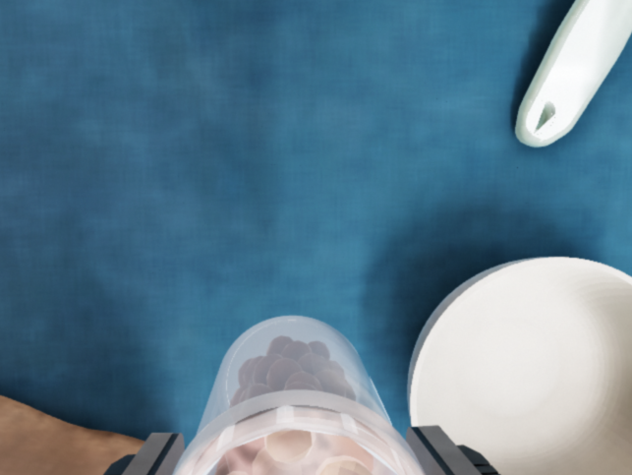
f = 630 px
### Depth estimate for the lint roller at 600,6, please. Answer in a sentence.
From the lens, the lint roller at 600,6 is about 28.5 centimetres away.

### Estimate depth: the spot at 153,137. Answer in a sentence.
The depth of the spot at 153,137 is 30.2 centimetres.

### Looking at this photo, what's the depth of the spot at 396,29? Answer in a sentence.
Seen from the camera, the spot at 396,29 lies at a depth of 30.6 centimetres.

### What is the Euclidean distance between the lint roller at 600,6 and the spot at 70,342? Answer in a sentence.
The estimated distance from the spot at 70,342 to the lint roller at 600,6 is 29.3 centimetres.

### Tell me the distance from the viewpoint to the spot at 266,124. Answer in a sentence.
The spot at 266,124 has a depth from the camera of 30.5 centimetres.

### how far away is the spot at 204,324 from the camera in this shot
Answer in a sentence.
The range from the camera to the spot at 204,324 is 31.1 centimetres.

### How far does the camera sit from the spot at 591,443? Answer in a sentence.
The spot at 591,443 appears at a camera distance of 30.5 centimetres.

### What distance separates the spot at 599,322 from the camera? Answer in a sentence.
The spot at 599,322 sits 30.4 centimetres from the camera.

